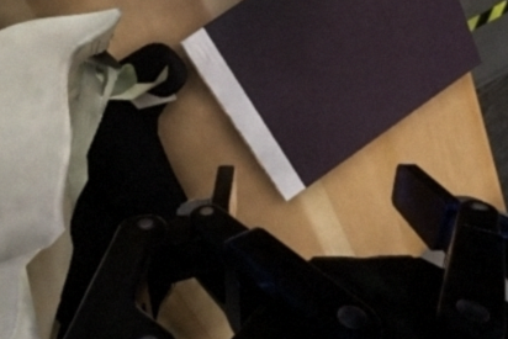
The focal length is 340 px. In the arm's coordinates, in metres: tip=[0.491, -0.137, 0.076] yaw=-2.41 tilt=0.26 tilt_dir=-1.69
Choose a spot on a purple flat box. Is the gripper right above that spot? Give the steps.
Purple flat box: at (318, 56)
Where the gripper would land: (259, 137)
Offset right in the image ~ 0.046 m
Offset up in the image ~ 0.062 m
Image right, in the arm's axes = (cos(yaw), sin(yaw)) = (cos(-2.41), sin(-2.41)) = (-0.744, -0.668)
Image up, in the arm's axes = (-sin(yaw), cos(yaw)) = (0.668, -0.744)
Move = offset right * image right + offset up * image up = 0.046 * (-0.744, -0.668) + 0.062 * (0.668, -0.744) = (0.007, -0.077) m
Target = tip + move = (0.491, -0.137) + (0.007, -0.077) = (0.498, -0.214) m
Distance to move = sqrt(0.007**2 + (-0.077)**2) = 0.077 m
Lined up (within 0.02 m)? 0.077 >= 0.02, so no
